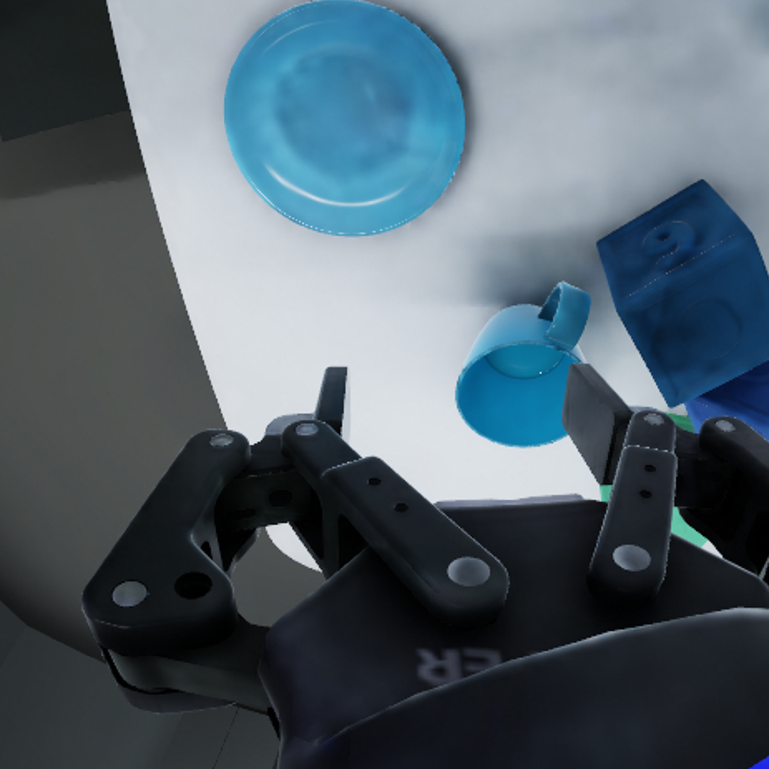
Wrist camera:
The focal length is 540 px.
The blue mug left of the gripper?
no

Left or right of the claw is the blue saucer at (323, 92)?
left

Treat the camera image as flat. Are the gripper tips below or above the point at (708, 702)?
above

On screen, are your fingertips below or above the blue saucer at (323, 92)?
below

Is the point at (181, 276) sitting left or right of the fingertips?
left

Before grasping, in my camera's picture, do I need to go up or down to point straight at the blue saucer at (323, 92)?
up

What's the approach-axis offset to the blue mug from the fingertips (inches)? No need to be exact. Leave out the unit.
3

